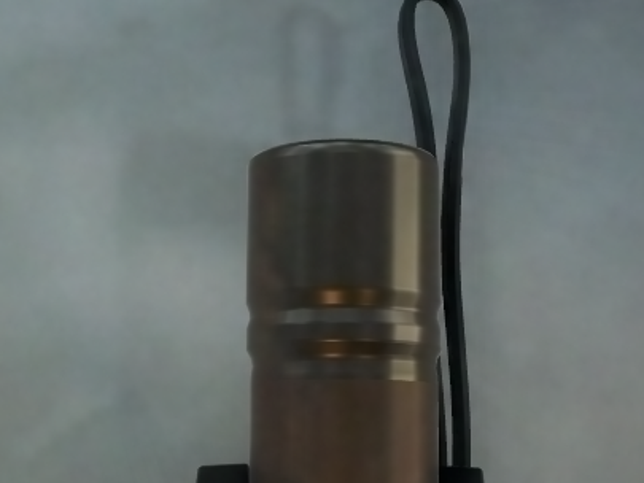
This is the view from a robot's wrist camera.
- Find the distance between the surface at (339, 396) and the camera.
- 17.1 centimetres
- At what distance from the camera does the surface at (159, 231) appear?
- 23.6 centimetres
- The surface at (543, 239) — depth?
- 23.7 centimetres
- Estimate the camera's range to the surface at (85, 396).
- 23.1 centimetres
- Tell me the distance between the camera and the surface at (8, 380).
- 23.1 centimetres
